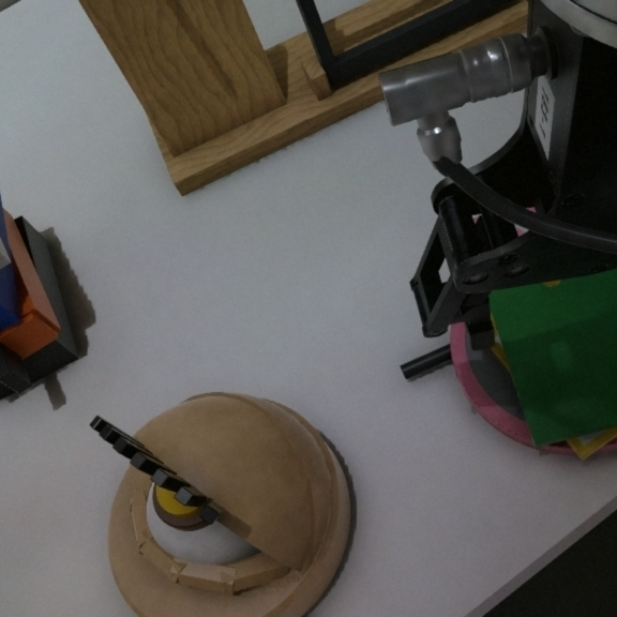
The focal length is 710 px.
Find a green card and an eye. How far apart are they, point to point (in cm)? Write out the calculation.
Green card: pixel (614, 374), depth ≈ 25.8 cm
Eye: pixel (239, 545), depth ≈ 23.4 cm
Difference in the image plane ≈ 14.3 cm
Depth difference = 25.8 - 23.4 = 2.4 cm
Distance = √(difference in the image plane² + depth difference²) = √(14.3² + 2.4²) = 14.5 cm
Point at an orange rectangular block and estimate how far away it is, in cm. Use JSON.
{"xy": [13, 348], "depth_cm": 30.1}
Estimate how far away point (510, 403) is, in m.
0.268
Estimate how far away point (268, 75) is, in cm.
35.9
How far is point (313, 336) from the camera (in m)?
0.310
